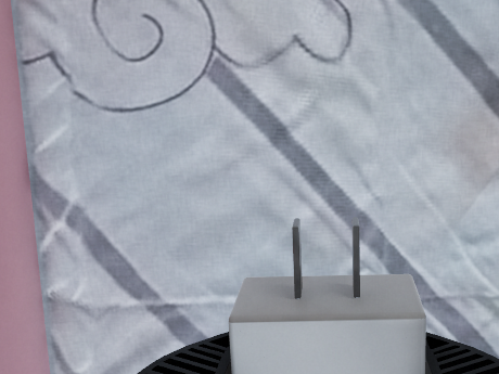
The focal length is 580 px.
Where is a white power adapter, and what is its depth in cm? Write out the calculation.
Pixel: (314, 360)
Endpoints: (228, 323), (426, 323)
Size in the image = 426 − 228 = 198 px
Real size ≈ 3.6 cm
Depth = focal length × real size ÷ size in the image = 580 × 3.6 ÷ 198 = 10.5 cm
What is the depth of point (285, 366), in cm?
10.8
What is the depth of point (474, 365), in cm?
11.2
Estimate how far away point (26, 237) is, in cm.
18.6
